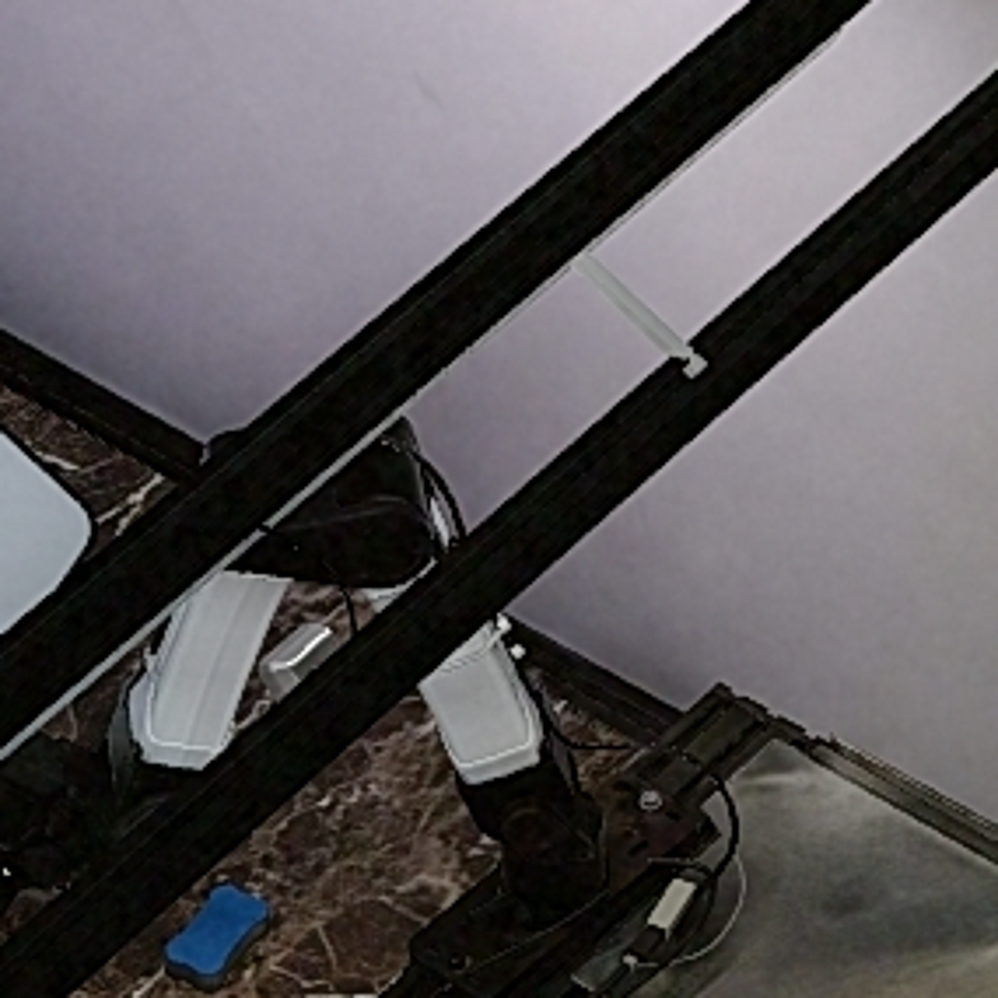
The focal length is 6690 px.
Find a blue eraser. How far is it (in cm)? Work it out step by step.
Position in the image: (236, 926)
Opposite edges: (183, 980), (251, 896)
Apparent size = sqrt((251 - 183)^2 + (980 - 896)^2) = 108 px
Actual size: about 7.1 cm
Distance from the camera = focal length * actual size / apparent size = 6690 * 7.1 / 108 = 439.8 cm
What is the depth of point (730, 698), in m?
4.285
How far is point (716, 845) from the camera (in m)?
4.196
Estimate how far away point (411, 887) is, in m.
4.196
